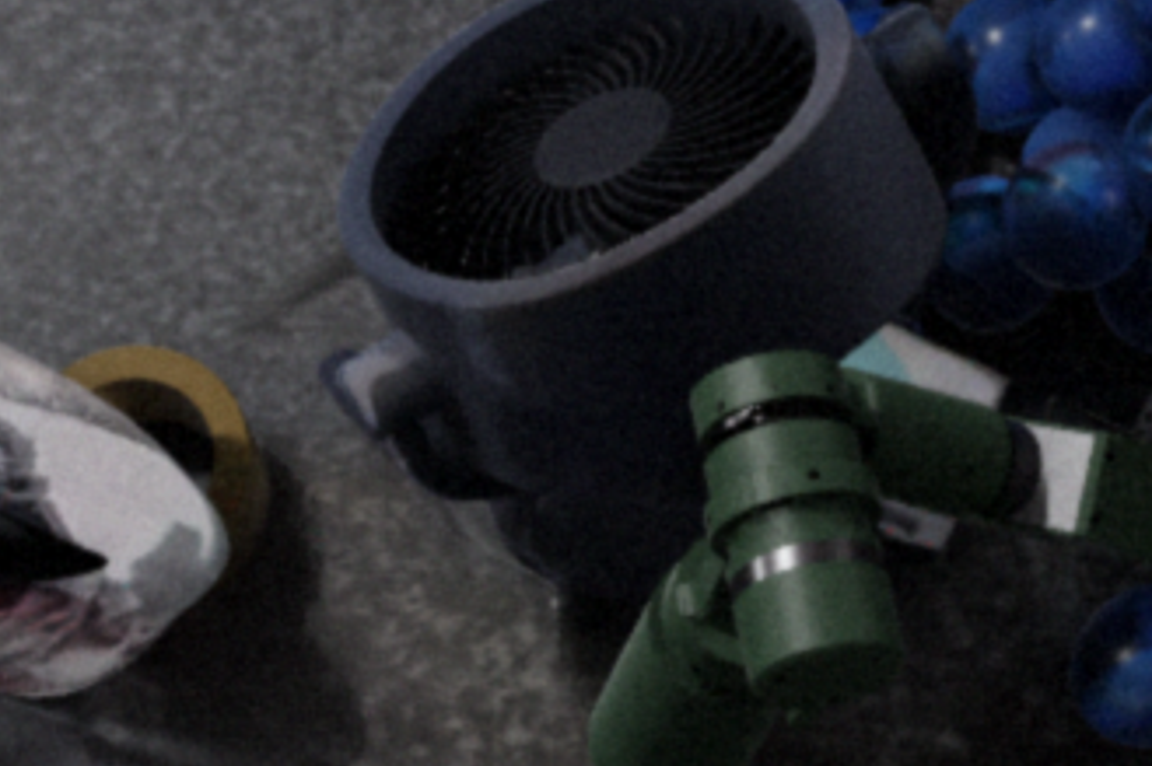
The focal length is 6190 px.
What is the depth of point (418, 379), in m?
2.493
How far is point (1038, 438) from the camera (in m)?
2.283
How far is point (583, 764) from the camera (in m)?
2.663
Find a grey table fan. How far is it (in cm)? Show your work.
Position in the image: (649, 260)
Opposite edges: (399, 468), (847, 21)
Size in the image = √((847 − 399)² + (468 − 21)²) = 633 px
Actual size ≈ 25.4 cm
Distance = focal length × actual size / size in the image = 6190 × 25.4 / 633 = 248.4 cm
